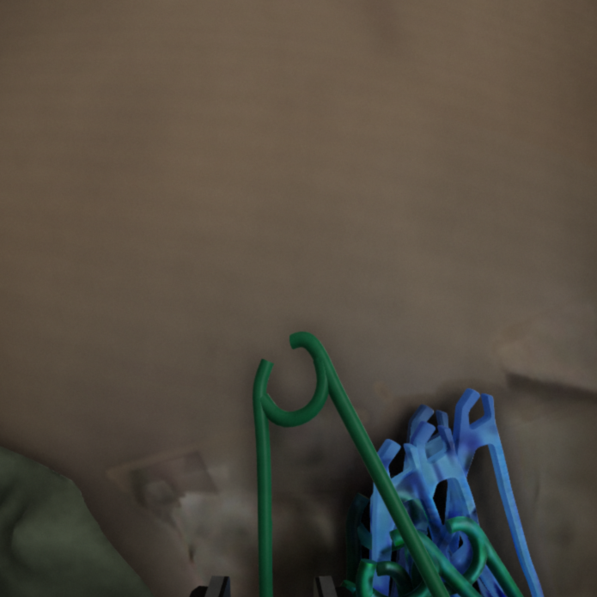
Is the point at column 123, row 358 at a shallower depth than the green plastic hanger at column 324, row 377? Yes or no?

No

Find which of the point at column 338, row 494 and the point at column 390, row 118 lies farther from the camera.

The point at column 390, row 118

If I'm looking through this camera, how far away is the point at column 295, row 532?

Approximately 22.7 centimeters

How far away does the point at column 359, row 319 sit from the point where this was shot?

Approximately 24.8 centimeters

